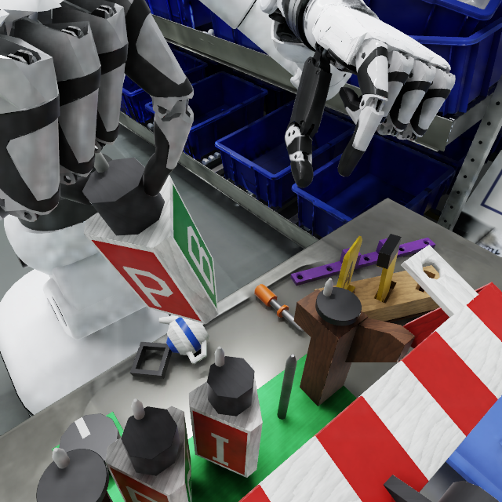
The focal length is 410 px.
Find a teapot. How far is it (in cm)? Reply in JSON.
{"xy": [190, 334], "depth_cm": 39.2}
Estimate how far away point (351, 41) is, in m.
0.256
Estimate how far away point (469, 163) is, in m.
1.058
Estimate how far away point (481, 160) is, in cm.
103.5
